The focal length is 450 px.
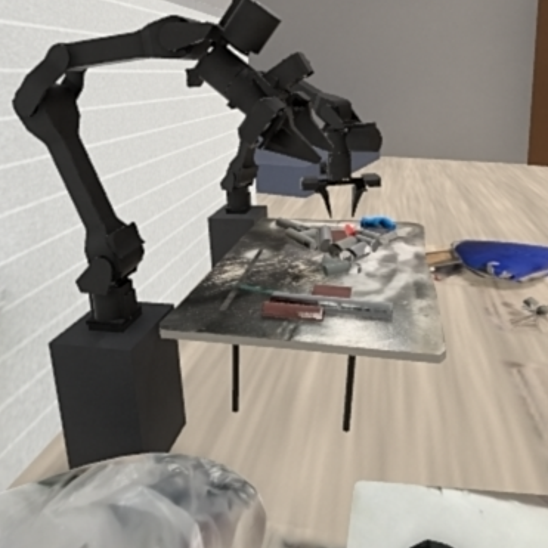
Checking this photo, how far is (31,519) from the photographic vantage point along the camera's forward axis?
2.206ft

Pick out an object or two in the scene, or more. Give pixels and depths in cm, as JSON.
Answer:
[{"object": "blue bag", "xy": [499, 263], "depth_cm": 130.9}, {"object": "long grey pipe", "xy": [384, 307], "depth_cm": 73.5}]

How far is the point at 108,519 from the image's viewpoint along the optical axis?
0.658 meters

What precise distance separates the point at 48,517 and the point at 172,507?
0.153 meters

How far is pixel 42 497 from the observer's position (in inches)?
27.78

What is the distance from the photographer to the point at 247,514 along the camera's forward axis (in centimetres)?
67.4

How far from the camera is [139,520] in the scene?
0.654 metres

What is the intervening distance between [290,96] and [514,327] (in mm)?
860

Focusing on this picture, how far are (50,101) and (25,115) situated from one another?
4.0 centimetres

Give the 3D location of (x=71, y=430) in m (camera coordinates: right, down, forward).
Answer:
(-0.319, 0.226, 0.825)

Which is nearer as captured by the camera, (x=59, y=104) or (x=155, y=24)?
(x=155, y=24)

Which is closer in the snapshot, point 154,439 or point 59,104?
point 59,104

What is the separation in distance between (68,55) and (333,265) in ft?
1.887

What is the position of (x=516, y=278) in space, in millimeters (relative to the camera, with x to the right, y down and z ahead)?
(721, -7, 1323)

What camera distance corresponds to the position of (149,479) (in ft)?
2.346

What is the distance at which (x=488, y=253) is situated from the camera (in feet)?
4.468

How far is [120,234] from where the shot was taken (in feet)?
2.338

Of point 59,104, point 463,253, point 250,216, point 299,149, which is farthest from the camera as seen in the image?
point 463,253
